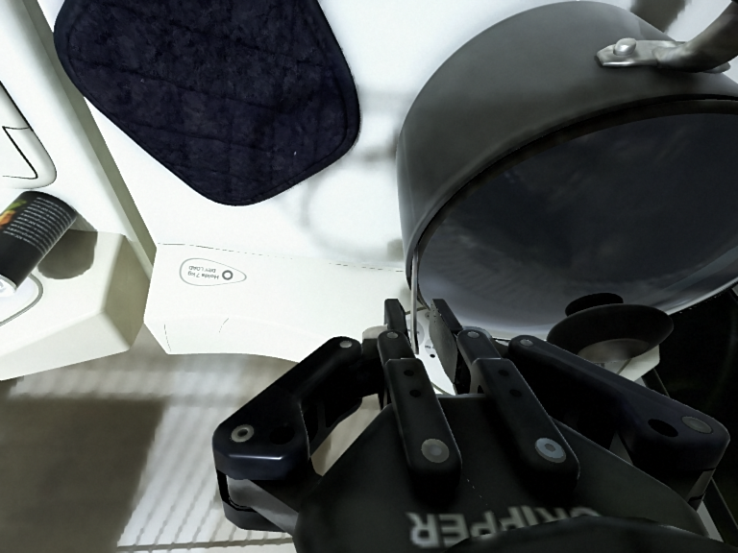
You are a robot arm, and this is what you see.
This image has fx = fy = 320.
What is the distance between the point at x=290, y=291 and the point at x=550, y=507, measured point to point in inches? Just the number.
Answer:
12.7
Compute the depth of the point at x=65, y=10 in camera coordinates. In inches, please. Just the number.
Answer:
6.9
Checking: how far is the point at x=598, y=9 from my camera right now in inches? Just the number.
Answer:
6.4
